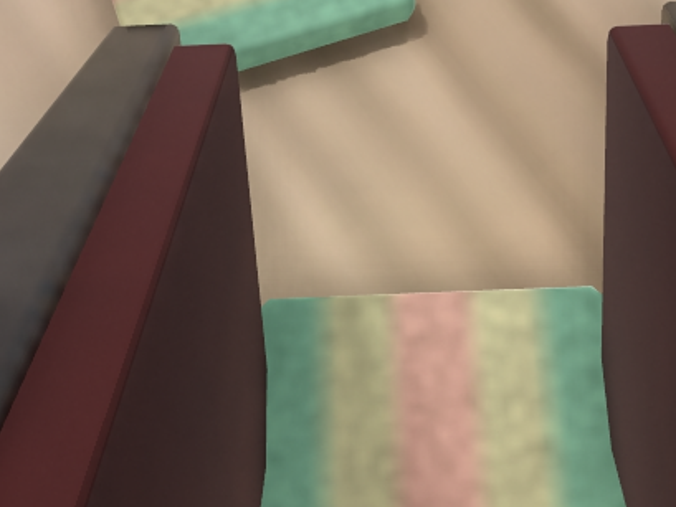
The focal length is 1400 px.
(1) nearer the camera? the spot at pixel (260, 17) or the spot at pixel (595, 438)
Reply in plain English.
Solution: The spot at pixel (595, 438) is closer to the camera.
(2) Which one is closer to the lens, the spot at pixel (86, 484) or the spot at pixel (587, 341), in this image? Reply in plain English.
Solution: Closer: the spot at pixel (86, 484)
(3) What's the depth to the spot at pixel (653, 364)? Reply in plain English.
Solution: Depth: 2.4 inches.
